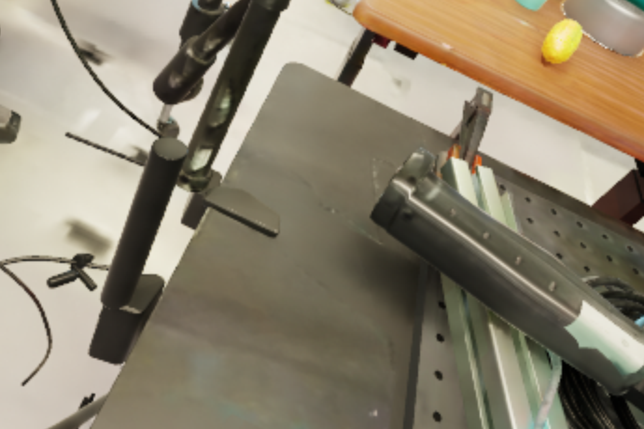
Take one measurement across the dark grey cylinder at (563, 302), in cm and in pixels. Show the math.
Real size: about 4.5 cm
Opposite edges: (535, 341), (581, 279)
Apparent size = sqrt((581 - 535)^2 + (341 - 279)^2) = 77 px
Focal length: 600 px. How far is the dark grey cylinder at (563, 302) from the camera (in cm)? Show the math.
Distance from the camera = focal length * real size / apparent size = 600 * 4.5 / 77 = 35.1 cm
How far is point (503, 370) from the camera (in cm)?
33.4
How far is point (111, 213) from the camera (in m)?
1.227
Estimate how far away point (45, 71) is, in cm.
143.8
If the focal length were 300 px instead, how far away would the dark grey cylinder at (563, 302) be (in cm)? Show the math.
Distance from the camera = focal length * real size / apparent size = 300 * 4.5 / 77 = 17.5 cm
